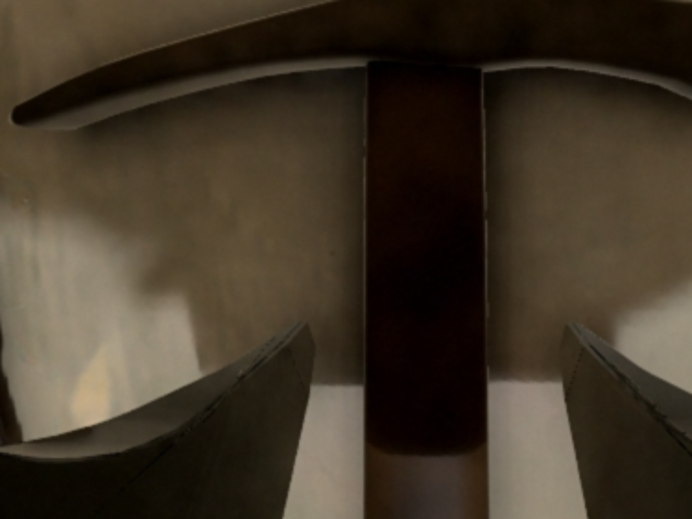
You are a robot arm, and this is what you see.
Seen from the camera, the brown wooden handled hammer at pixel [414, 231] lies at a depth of 14.2 centimeters.
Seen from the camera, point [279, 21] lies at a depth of 13.4 centimeters.
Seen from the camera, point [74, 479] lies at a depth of 6.5 centimeters.
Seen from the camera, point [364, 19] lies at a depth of 13.1 centimeters.
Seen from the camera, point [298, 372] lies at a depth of 14.1 centimeters.
